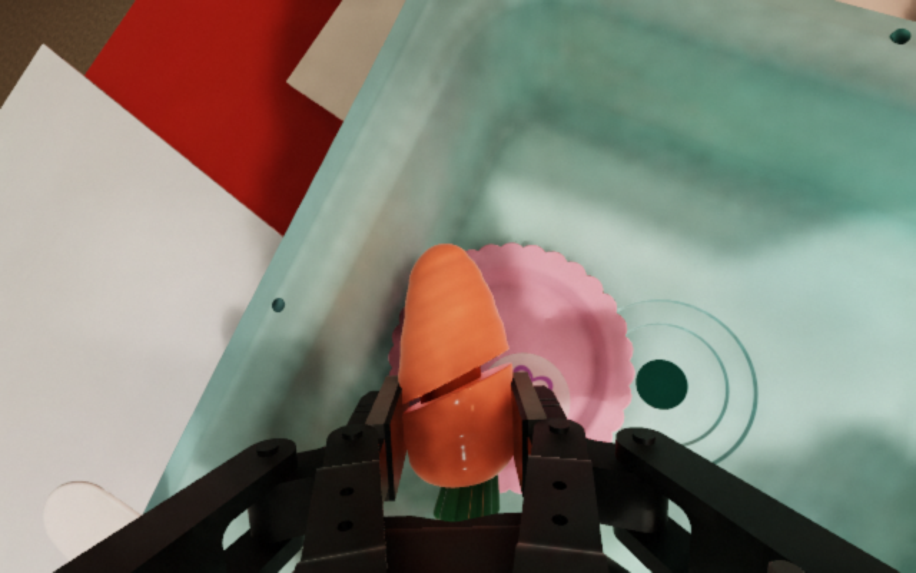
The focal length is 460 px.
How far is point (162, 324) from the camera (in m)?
0.272
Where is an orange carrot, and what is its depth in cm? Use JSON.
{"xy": [448, 307], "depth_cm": 13.8}
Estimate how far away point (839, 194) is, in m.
0.150
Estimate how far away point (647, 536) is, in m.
0.102
